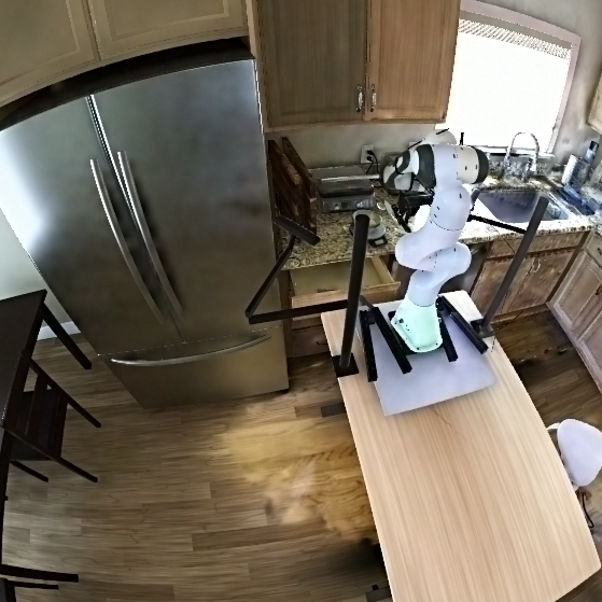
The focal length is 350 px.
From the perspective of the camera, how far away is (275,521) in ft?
5.17

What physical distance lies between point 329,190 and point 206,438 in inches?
59.83

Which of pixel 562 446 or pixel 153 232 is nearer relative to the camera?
pixel 153 232

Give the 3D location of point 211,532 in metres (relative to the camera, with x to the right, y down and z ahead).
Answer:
(-0.453, 1.205, 1.527)

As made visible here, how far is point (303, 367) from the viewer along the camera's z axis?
7.246 ft

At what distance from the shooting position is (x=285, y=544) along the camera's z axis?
4.905 ft

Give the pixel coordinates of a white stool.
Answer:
[583,459]

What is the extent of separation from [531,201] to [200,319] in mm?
2333

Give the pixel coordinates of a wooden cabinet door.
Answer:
(574, 304)

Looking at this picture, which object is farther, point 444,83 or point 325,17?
point 444,83

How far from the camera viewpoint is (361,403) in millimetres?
1163

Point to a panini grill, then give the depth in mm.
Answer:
(341,197), 1689 mm

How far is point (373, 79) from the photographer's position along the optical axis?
125.7cm

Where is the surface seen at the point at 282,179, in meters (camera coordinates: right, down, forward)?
(-0.081, -0.559, 1.561)

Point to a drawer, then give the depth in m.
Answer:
(596,242), 1.788 m

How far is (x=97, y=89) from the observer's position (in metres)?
0.74

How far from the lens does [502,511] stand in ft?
2.85

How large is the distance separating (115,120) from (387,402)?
1210 millimetres

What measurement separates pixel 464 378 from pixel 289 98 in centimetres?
128.6

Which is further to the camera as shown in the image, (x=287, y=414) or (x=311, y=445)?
(x=287, y=414)

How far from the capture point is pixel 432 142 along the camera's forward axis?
0.88 meters
